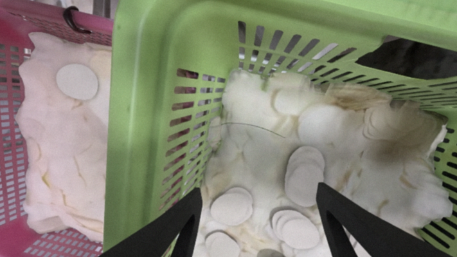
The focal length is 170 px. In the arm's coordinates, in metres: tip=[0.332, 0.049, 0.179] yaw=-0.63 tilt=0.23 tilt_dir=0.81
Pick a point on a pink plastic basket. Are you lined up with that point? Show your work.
Pink plastic basket: pixel (14, 34)
Spot straight below the gripper: (251, 130)
Offset right in the picture ≈ -0.325 m
Offset up in the picture ≈ 0.149 m
Picture right, in the arm's axes = (cos(yaw), sin(yaw)) = (cos(-0.63), sin(-0.63)) = (0.808, -0.589)
Picture up, in the arm's axes = (-sin(yaw), cos(yaw)) = (0.589, 0.808)
Move = offset right * picture right + offset up * picture up = -0.325 * (0.808, -0.589) + 0.149 * (0.589, 0.808) = (-0.175, 0.312) m
Target = tip + move = (0.332, 0.049) + (-0.175, 0.312) = (0.157, 0.361) m
Length of the move = sqrt((-0.175)^2 + 0.312^2) = 0.358 m
Lined up (within 0.02 m)? 0.358 >= 0.02, so no
